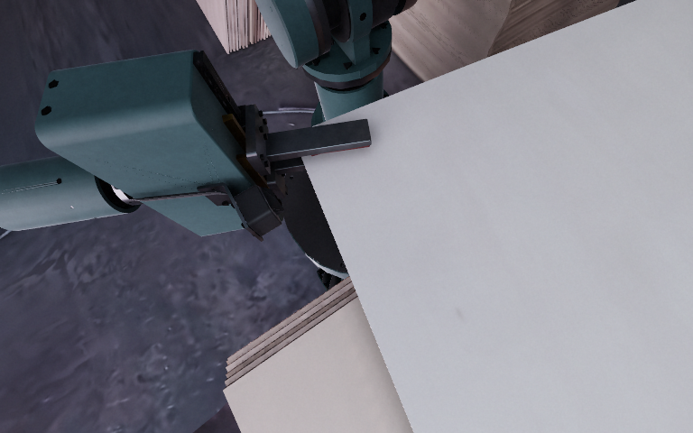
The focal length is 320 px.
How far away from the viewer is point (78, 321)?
1.202m

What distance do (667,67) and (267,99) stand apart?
1.441 meters

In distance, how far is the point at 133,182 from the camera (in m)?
0.189

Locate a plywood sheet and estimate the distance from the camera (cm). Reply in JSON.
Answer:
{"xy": [282, 332], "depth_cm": 21.0}

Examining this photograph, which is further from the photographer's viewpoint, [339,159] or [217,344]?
[217,344]

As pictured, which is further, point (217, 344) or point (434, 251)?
point (217, 344)

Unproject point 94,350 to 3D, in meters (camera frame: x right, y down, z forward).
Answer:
(-0.906, 0.482, 1.157)

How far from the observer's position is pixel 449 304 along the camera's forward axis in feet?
0.575

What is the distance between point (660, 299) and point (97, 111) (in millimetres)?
292

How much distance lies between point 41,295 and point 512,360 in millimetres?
1697

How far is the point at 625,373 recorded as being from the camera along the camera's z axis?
157 millimetres

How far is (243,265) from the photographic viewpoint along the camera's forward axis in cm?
120.4

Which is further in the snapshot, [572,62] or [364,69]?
[364,69]

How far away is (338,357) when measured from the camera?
19.0cm

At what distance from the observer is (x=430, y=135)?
21.3 cm

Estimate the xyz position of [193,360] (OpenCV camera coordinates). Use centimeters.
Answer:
(-52.5, 49.4, 110.6)

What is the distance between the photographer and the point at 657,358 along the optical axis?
158mm

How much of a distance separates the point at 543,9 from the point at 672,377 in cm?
108.0
